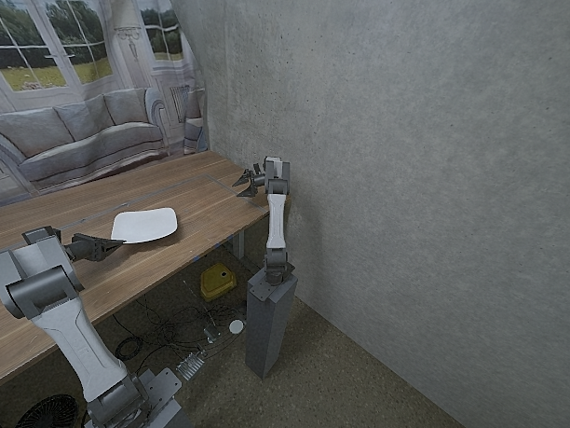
<question>How much farther from the camera is the yellow plastic container at x=224, y=281 than the white rounded rectangular panel at x=131, y=227 in cm?</question>
<answer>80.8 centimeters</answer>
<question>What is the depth value of the floor fan at x=57, y=424 in cm?</question>
<answer>115.9 centimeters</answer>
<question>At what distance from the camera does the point at x=329, y=276 appear in cm?</question>
<answer>145.9 centimeters</answer>
<question>Need to know if the point at x=100, y=407 is further from the camera than the point at x=226, y=208. Write 1 for yes and 0 for no.</question>
<answer>0</answer>
<question>Between the white rounded rectangular panel at x=131, y=227 and the yellow plastic container at x=224, y=281, how far is it in cm?</question>
<answer>94.0 centimeters</answer>
<question>What is the distance between the camera and the point at x=438, y=198 in cm?</question>
<answer>83.2 centimeters</answer>
<question>Does the gap between the lens and the point at x=35, y=170 exceed 60 centimeters? Write 1 for yes and 0 for no.</question>
<answer>1</answer>
